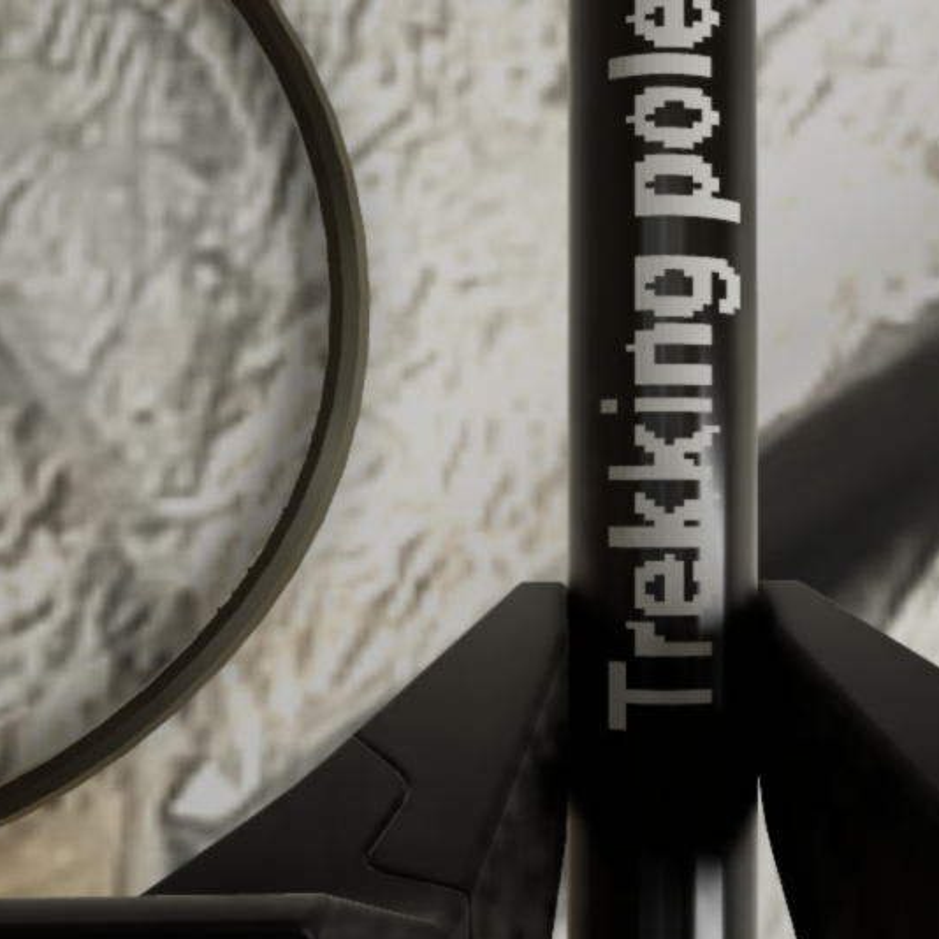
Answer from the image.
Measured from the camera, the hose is nineteen centimetres away.
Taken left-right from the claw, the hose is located eight centimetres to the left.
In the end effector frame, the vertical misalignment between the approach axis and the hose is six centimetres down.
